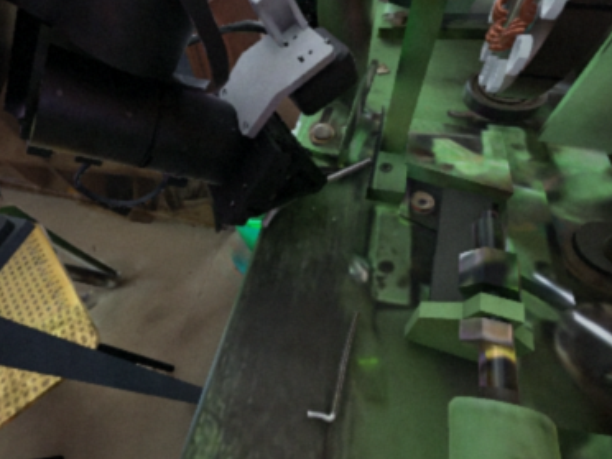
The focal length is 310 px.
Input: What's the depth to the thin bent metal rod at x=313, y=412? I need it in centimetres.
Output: 19.8 cm
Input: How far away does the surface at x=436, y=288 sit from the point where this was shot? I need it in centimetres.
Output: 22.9 cm
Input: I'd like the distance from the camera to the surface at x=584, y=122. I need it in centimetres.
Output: 29.5 cm
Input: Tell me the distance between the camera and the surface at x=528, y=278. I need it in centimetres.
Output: 23.0 cm
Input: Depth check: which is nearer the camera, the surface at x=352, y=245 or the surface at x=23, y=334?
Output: the surface at x=352, y=245
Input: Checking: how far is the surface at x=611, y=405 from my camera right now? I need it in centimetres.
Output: 19.9 cm
